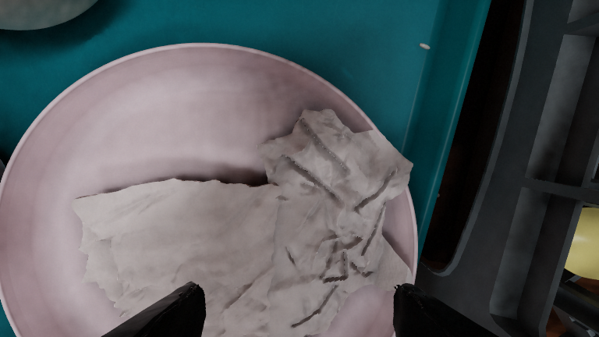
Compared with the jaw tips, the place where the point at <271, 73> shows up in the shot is higher.
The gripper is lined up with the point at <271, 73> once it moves 1.3 cm left and 6.3 cm up.
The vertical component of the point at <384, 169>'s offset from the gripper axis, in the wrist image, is 2.4 cm up.
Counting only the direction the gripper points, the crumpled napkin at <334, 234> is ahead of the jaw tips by 4.8 cm.
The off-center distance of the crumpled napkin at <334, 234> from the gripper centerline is 1.6 cm right.
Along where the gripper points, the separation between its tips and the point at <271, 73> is 6.9 cm.
